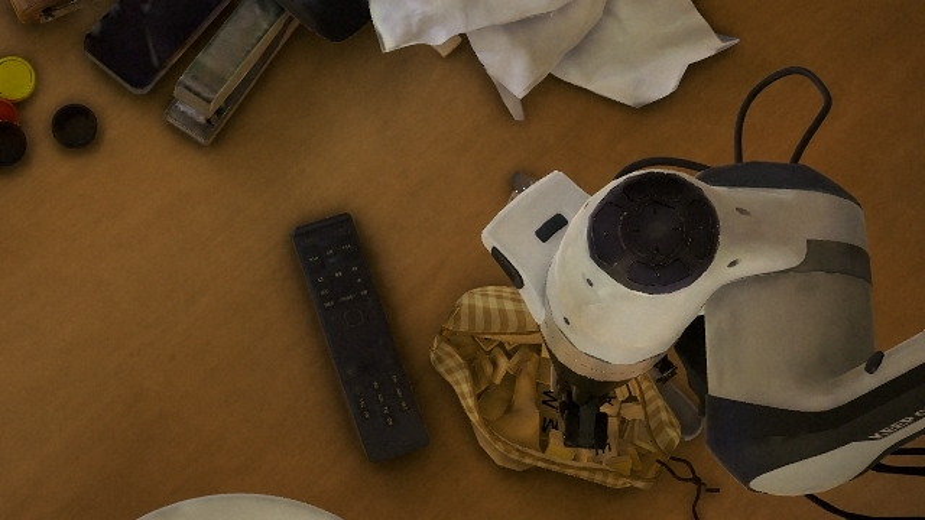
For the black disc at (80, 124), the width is 0.03 m.
